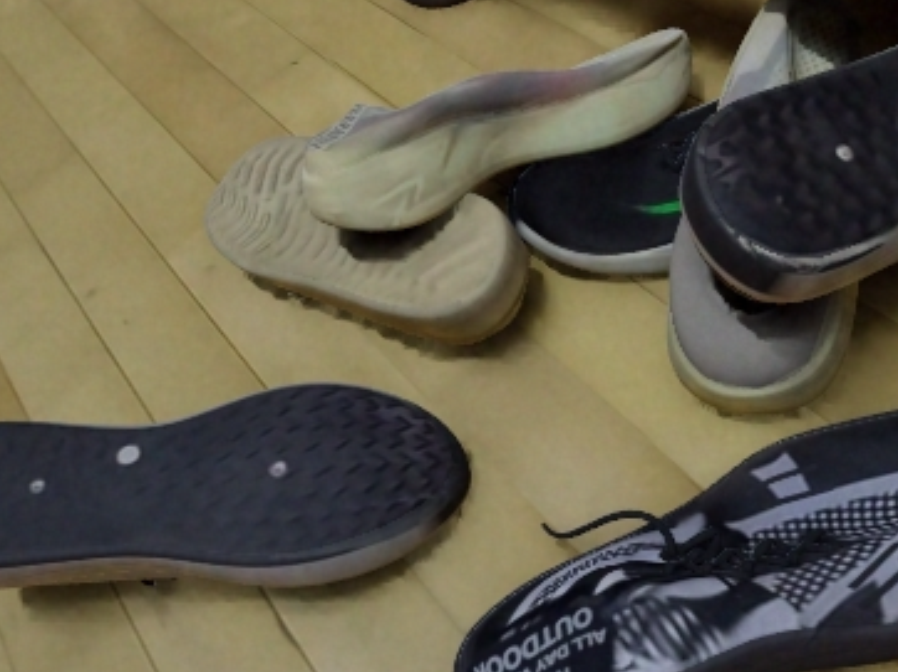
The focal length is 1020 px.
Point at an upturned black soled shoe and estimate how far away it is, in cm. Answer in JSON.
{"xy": [353, 484], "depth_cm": 47.3}
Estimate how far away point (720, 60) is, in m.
0.637
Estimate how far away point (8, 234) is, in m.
0.754
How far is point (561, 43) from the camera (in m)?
0.695
